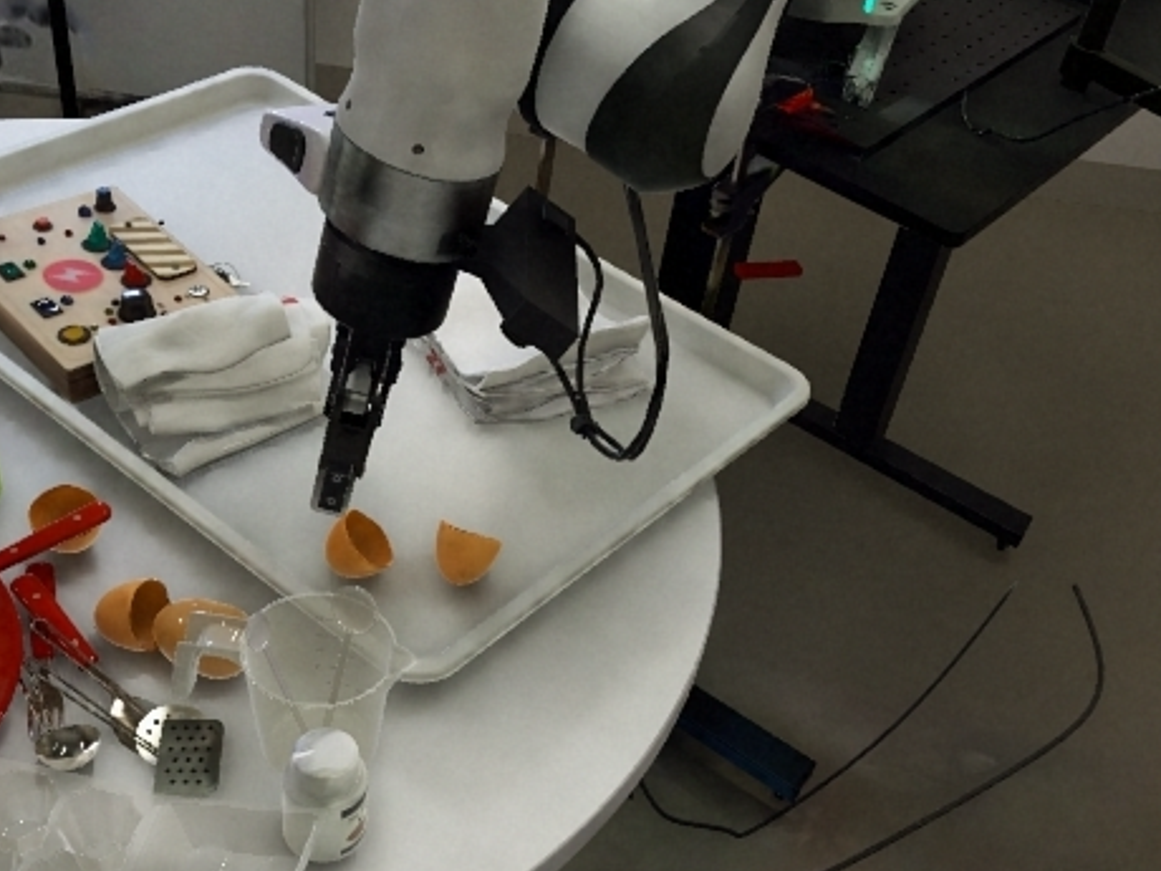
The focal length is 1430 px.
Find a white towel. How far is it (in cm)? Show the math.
Location: (203, 379)
Endpoints: (111, 410), (324, 358)
Span in the image = √((324 - 111)² + (410 - 358)²) = 219 px
True span ≈ 15.0 cm
Distance = focal length × true span / span in the image = 1430 × 15.0 / 219 = 97.9 cm
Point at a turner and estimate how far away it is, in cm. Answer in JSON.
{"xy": [177, 776], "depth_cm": 80.2}
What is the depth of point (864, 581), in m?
2.097
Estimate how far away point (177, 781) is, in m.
0.801
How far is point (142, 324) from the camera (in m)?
0.959
